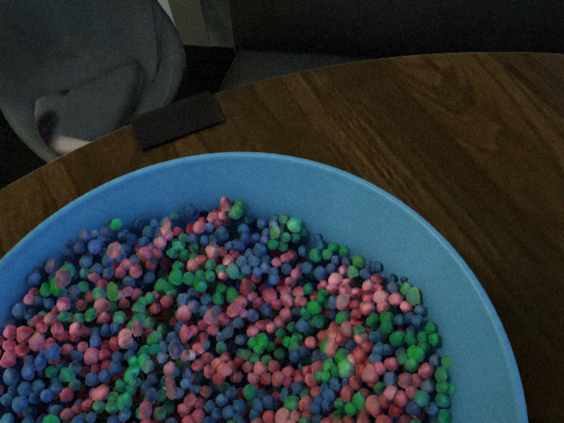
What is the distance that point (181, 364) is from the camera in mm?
187

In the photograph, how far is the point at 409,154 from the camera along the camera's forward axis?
0.927 feet

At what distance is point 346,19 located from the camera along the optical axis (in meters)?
1.241

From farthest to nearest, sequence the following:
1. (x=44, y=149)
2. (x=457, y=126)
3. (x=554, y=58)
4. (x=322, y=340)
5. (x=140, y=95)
(x=140, y=95)
(x=44, y=149)
(x=554, y=58)
(x=457, y=126)
(x=322, y=340)

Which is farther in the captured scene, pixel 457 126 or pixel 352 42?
pixel 352 42

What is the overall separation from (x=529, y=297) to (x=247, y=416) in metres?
0.132

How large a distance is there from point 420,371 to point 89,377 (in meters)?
0.110

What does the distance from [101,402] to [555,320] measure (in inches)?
7.18

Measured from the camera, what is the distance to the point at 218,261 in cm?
21.1

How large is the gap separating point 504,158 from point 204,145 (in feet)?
0.526

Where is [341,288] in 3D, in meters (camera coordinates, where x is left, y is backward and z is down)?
(-0.022, -0.193, 0.028)

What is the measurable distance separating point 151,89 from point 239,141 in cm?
104.1

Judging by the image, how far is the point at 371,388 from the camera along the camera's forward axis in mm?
191

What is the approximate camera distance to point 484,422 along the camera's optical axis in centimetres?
15.2

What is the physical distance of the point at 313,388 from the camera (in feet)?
0.609

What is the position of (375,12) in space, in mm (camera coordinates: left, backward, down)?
(-213, -1211, -451)

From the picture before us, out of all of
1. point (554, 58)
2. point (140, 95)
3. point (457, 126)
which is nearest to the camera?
point (457, 126)

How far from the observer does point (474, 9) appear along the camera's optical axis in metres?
1.145

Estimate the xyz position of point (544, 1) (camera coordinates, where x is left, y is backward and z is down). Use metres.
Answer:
(-0.540, -1.096, -0.431)

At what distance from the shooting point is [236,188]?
0.683 feet

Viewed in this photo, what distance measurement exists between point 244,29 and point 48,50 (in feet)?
1.514

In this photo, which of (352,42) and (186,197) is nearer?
(186,197)

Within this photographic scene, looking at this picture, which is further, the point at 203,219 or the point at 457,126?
the point at 457,126
